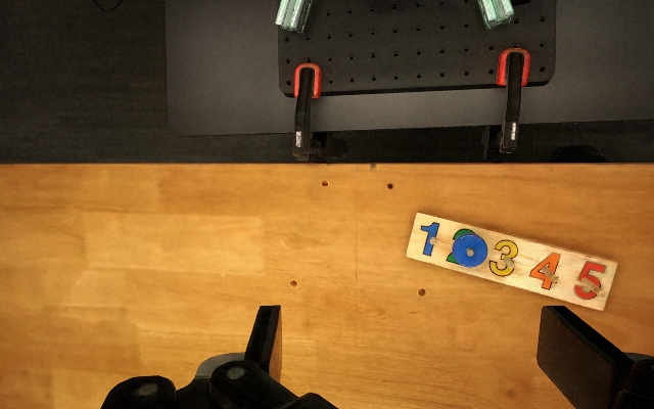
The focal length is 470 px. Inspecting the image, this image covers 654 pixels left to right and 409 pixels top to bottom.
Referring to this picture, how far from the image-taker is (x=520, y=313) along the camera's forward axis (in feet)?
1.75

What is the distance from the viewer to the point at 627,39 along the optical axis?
0.49 meters

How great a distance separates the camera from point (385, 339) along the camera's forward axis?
572 millimetres

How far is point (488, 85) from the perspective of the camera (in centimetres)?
51.3

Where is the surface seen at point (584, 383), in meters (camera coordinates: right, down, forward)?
(0.071, 0.050, 0.130)

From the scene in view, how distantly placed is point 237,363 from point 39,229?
2.254 feet

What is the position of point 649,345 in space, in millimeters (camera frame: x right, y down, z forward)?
(347, 151, 506)

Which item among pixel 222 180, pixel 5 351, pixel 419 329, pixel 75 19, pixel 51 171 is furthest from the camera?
pixel 75 19

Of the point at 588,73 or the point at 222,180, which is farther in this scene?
the point at 222,180

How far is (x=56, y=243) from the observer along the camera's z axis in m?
0.67

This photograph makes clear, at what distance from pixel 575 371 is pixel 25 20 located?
1912 millimetres

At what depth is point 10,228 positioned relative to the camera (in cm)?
68.8

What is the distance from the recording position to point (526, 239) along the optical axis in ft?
1.69

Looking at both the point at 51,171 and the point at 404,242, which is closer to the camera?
the point at 404,242

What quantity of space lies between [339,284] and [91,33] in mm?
1377

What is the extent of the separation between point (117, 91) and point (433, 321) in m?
1.34

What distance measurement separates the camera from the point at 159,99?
1.48 meters
